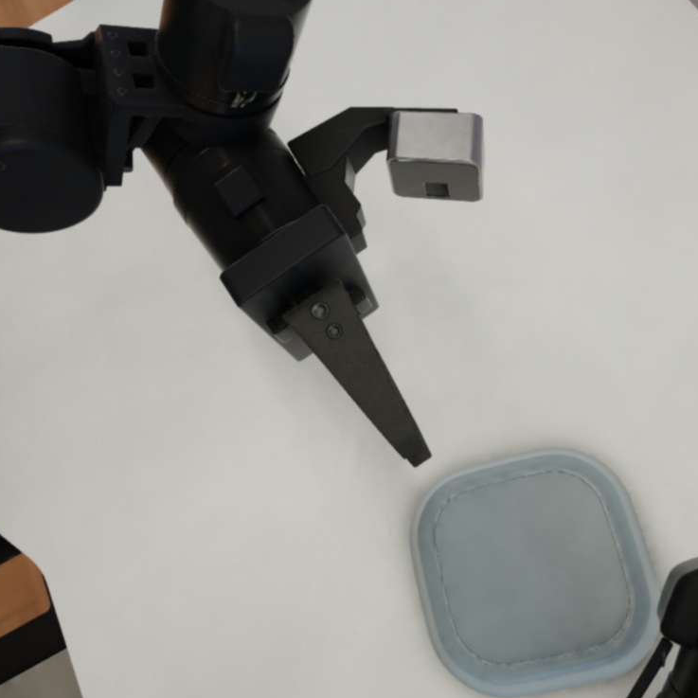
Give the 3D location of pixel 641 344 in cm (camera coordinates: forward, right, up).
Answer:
(49.5, 17.8, 0.3)

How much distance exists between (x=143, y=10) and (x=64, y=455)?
1.225ft

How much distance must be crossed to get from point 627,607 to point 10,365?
1.468ft

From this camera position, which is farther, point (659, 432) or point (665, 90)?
point (665, 90)

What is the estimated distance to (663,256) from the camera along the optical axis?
1.671 feet

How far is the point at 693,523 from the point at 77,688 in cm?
45.1

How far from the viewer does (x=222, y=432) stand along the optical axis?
542 millimetres

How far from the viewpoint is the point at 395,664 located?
470 millimetres

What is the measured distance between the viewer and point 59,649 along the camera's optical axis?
62.8cm

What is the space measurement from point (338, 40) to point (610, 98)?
8.21 inches

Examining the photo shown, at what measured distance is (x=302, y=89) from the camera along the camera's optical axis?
0.616 metres

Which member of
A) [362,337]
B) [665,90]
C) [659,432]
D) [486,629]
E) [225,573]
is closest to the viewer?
[362,337]

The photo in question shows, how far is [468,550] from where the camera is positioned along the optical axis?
45.7cm

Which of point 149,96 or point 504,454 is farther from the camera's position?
point 504,454

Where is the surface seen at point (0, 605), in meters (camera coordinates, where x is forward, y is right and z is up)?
(1.292, -0.552, -0.406)

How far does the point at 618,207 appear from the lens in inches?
20.72

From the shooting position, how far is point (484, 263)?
0.536 m

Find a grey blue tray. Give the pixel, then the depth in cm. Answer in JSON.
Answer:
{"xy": [527, 622], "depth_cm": 43.8}
